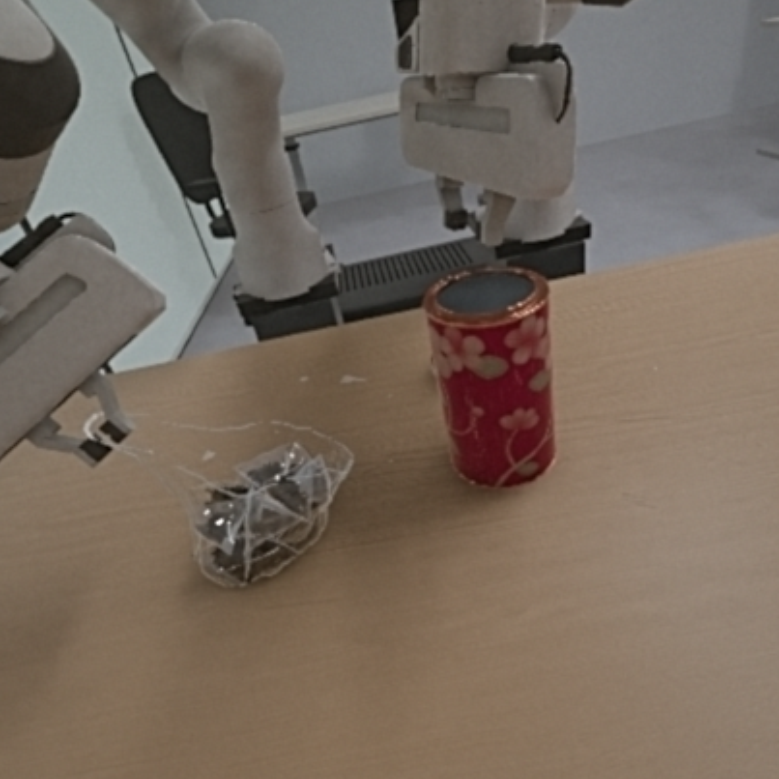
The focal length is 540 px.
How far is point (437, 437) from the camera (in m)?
0.568
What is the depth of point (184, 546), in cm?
50.3
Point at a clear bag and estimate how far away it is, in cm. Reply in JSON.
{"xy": [167, 459], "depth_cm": 44.1}
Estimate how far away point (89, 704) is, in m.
0.391
